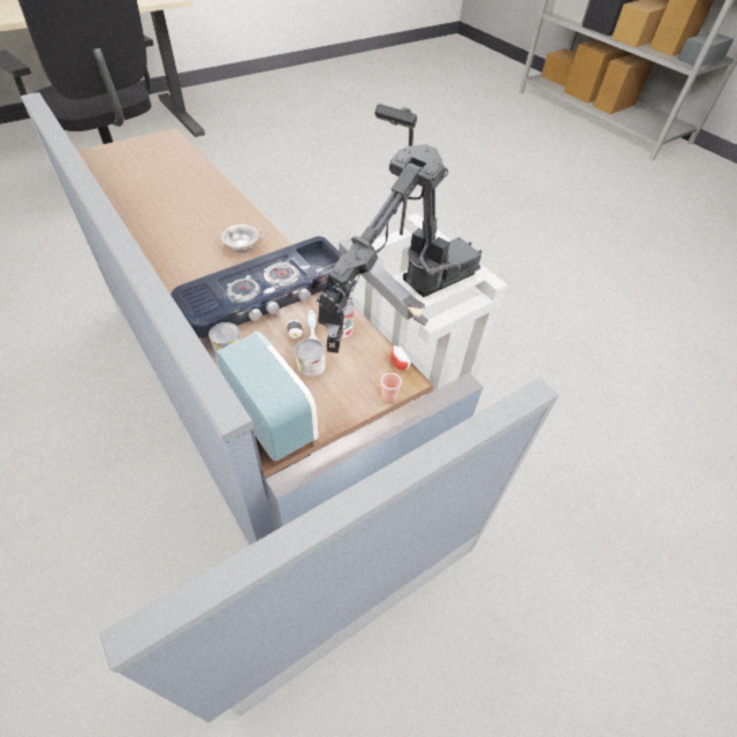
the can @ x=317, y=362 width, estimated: 0.06 m
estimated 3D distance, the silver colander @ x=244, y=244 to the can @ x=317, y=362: 0.51 m
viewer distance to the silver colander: 1.39 m
